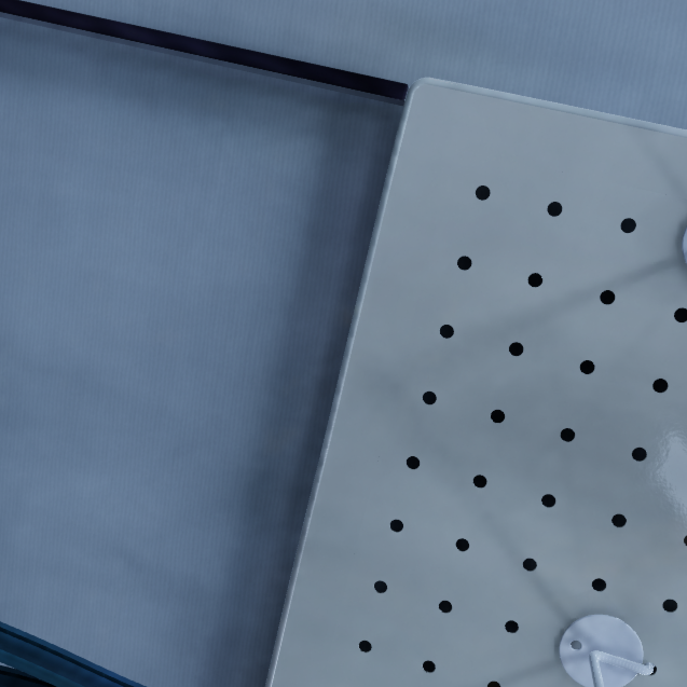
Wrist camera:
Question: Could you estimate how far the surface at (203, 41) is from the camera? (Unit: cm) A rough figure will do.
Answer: Roughly 38 centimeters.

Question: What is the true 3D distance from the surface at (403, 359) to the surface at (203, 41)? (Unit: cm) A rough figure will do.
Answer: Roughly 16 centimeters.

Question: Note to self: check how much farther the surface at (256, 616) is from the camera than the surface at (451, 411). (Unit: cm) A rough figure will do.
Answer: Roughly 6 centimeters.

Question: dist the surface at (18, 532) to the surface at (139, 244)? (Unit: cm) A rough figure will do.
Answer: Roughly 16 centimeters.

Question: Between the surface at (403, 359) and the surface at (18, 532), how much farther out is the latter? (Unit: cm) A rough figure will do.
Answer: Roughly 8 centimeters.

